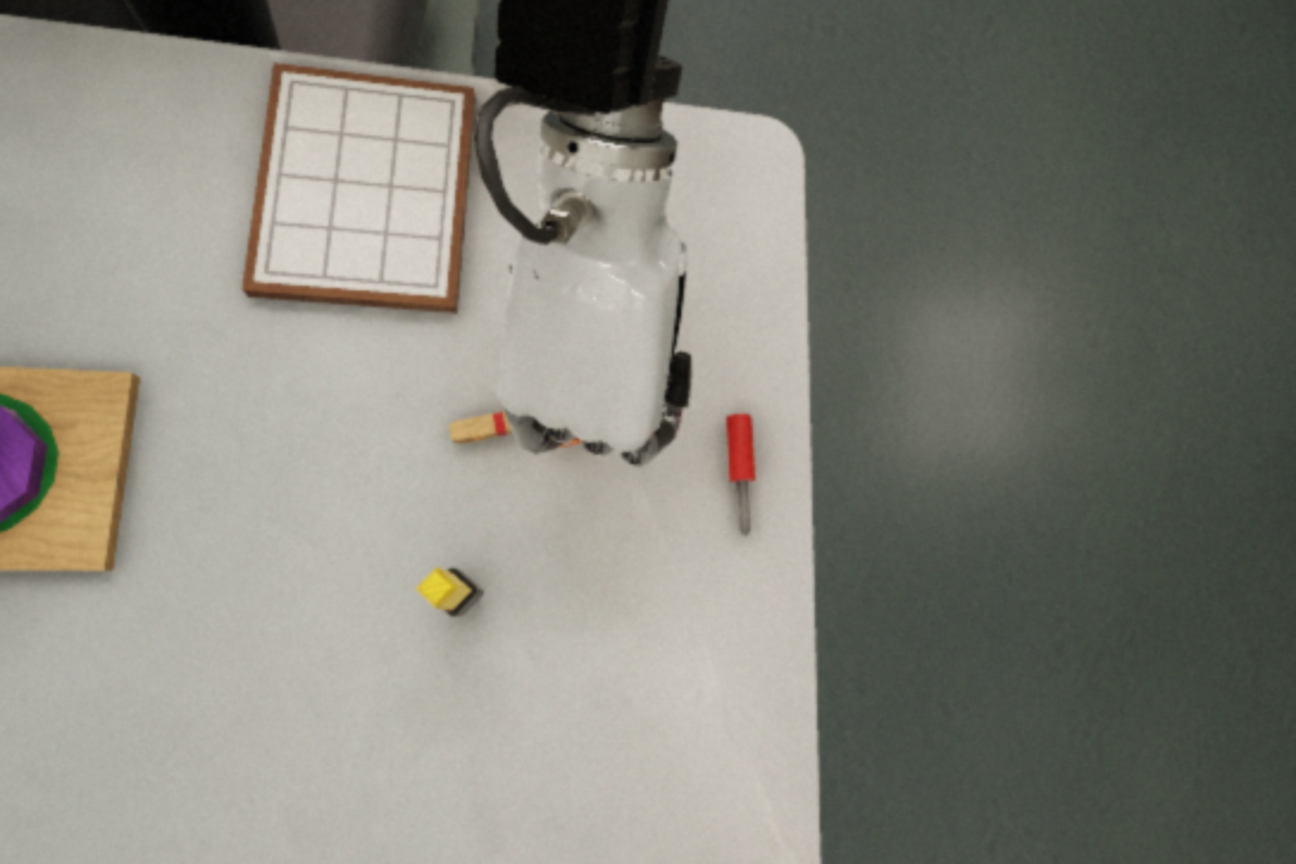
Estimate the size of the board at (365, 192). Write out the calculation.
Real size: about 12.2 cm
Edge pixels: (257, 178), (466, 205)
Size in pixels = sqrt((466 - 257)^2 + (205 - 178)^2) = 211 px
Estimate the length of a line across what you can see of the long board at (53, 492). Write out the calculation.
Real size: about 11.1 cm
Edge pixels: (53, 368), (53, 571)
Size in pixels = 571 - 368 = 203 px
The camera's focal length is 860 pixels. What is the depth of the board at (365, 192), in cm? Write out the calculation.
Depth = focal length * real size / size in pixels = 860 * 12.2 / 211 = 49.7 cm
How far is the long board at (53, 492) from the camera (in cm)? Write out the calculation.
Depth = focal length * real size / size in pixels = 860 * 11.1 / 203 = 47.0 cm
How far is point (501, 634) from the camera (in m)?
0.504
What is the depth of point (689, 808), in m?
0.505
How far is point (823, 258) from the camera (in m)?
1.354
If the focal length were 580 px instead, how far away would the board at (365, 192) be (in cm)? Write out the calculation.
Depth = focal length * real size / size in pixels = 580 * 12.2 / 211 = 33.5 cm
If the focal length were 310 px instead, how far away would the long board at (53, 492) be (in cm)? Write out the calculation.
Depth = focal length * real size / size in pixels = 310 * 11.1 / 203 = 17.0 cm
